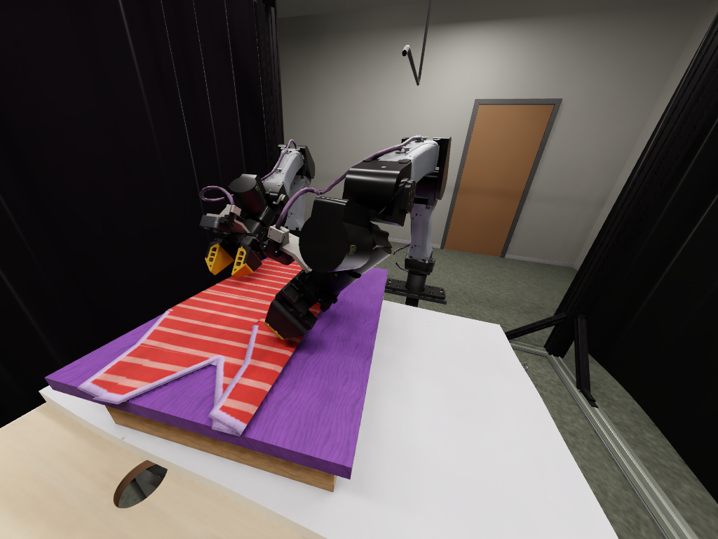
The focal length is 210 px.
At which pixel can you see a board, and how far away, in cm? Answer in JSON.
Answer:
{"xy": [325, 415], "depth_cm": 22.4}

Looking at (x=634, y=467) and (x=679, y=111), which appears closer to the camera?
(x=634, y=467)

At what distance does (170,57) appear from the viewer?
3.582ft

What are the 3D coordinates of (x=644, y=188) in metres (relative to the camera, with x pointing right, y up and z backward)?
(1.338, 0.379, -0.985)

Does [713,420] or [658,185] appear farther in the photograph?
[658,185]

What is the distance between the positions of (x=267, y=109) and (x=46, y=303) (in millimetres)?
1502

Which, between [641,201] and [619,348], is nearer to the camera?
[641,201]

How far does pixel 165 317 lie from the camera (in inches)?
13.45

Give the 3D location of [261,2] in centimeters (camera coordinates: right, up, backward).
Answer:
(-56.1, 153.0, -120.6)

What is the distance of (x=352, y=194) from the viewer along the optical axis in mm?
261

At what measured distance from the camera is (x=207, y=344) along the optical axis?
11.69 inches

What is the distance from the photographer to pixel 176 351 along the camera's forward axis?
282mm

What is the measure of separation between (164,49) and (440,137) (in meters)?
1.578

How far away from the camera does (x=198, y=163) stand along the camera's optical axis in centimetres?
136.6

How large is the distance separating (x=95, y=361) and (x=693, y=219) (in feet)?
7.085

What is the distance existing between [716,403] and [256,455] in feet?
5.480

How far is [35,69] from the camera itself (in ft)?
2.519

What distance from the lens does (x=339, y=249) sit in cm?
18.9
